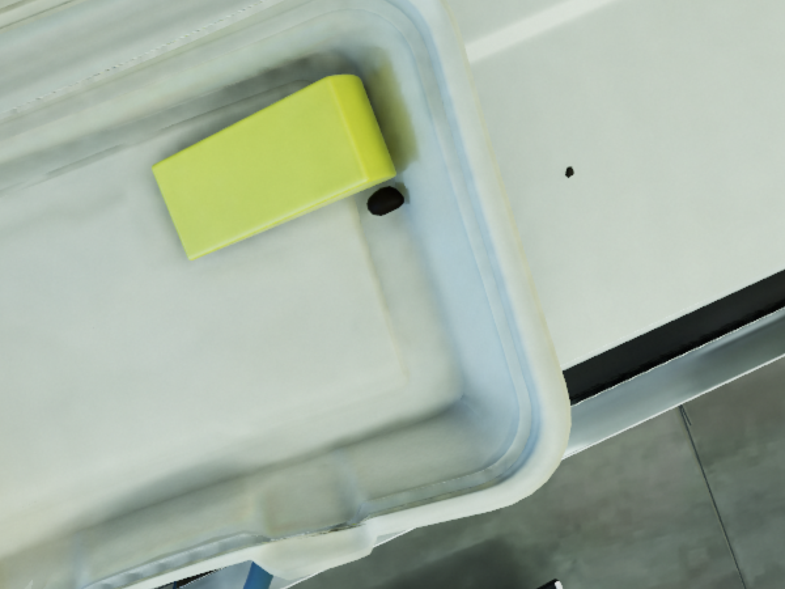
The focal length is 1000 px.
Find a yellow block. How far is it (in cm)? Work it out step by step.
Pixel: (314, 139)
Edges: (167, 206), (376, 120)
Size in pixels = sqrt((376 - 167)**2 + (206 - 120)**2) = 226 px
Physical size ~ 6.2 cm
Distance = focal length * physical size / size in pixels = 1000 * 6.2 / 226 = 27.4 cm
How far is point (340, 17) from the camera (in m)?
0.251
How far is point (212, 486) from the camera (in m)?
0.296
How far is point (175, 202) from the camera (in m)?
0.282
